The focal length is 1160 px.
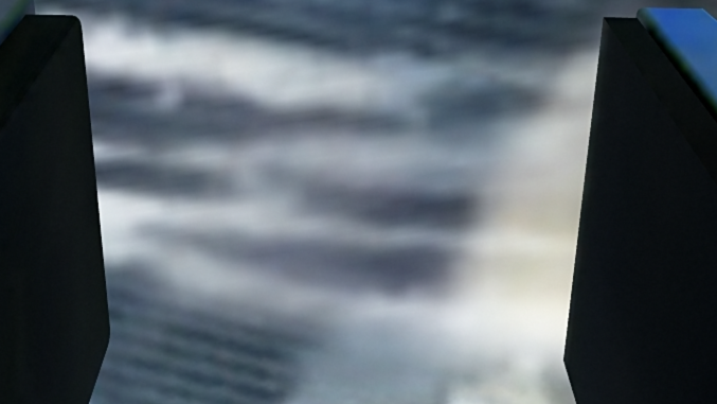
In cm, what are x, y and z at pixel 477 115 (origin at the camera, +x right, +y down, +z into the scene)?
(1.2, -0.9, 12.2)

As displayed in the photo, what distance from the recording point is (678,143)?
53 millimetres

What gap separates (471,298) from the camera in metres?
0.13

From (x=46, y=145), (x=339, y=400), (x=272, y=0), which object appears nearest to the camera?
(x=46, y=145)

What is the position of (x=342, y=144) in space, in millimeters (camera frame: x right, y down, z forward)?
(-2, -6, 123)

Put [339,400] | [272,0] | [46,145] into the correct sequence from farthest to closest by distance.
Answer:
[339,400], [272,0], [46,145]

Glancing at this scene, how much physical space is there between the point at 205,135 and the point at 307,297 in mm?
22

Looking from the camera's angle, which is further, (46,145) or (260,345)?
(260,345)

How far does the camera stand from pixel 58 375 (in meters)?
0.06

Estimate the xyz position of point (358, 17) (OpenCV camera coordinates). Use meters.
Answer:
(0.000, -0.018, 0.117)

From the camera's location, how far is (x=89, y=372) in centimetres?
7.2

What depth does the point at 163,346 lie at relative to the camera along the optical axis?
5.26 inches

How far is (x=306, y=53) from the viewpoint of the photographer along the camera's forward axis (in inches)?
4.67

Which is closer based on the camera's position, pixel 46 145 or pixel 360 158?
pixel 46 145

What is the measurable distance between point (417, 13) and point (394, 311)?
0.114 ft

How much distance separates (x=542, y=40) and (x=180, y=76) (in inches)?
1.46

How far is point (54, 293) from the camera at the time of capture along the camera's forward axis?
0.06m

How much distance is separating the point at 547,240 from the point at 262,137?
33 millimetres

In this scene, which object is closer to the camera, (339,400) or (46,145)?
(46,145)

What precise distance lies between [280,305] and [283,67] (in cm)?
2.8

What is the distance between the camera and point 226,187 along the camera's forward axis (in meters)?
0.12

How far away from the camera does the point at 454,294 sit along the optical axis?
0.13 meters
